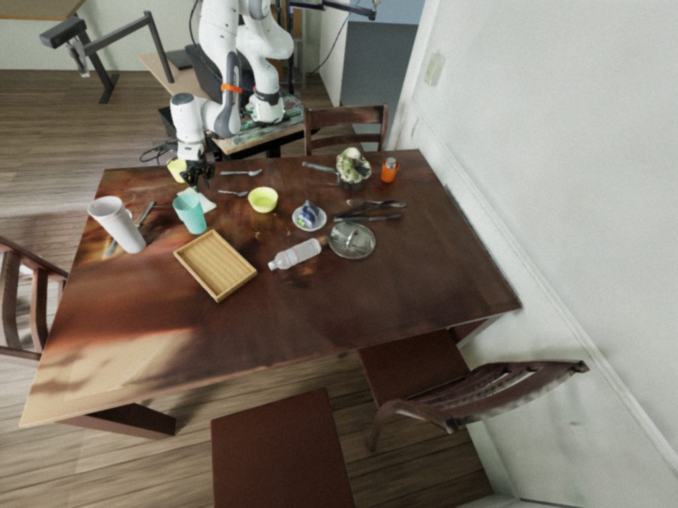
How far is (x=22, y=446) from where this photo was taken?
125.3 centimetres

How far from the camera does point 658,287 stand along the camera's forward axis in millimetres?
673

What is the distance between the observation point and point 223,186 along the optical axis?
1.262 meters

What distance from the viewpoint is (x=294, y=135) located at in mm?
1606

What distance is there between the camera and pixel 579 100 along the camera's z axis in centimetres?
78.6

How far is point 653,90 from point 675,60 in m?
0.057

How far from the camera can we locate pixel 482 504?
1211 mm

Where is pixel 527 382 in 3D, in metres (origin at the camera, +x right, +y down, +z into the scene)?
(0.495, 0.338, 0.754)

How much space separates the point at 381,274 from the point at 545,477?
0.949m

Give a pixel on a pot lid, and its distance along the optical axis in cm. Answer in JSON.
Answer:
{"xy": [342, 235], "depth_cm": 114.9}

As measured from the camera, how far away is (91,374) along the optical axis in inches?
30.76

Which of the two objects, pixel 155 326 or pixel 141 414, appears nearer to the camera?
pixel 155 326

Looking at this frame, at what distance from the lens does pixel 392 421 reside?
1.457 meters

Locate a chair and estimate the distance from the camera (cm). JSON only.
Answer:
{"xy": [416, 385], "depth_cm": 112.6}

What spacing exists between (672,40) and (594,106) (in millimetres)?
166

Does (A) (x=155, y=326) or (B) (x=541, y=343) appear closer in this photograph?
(A) (x=155, y=326)

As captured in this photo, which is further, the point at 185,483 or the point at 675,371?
the point at 185,483

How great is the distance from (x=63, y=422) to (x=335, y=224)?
3.376 feet

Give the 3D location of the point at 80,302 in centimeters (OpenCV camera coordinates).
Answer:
(-80.7, 15.2, 89.6)
